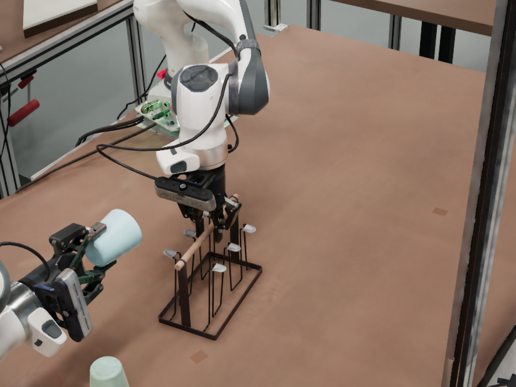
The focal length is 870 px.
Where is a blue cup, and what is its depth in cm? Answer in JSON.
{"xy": [118, 225], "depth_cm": 146.7}
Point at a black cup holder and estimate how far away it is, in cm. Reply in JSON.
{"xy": [182, 301], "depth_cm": 169.0}
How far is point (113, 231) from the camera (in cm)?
145.8
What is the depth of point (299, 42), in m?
2.790
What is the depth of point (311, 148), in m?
2.262
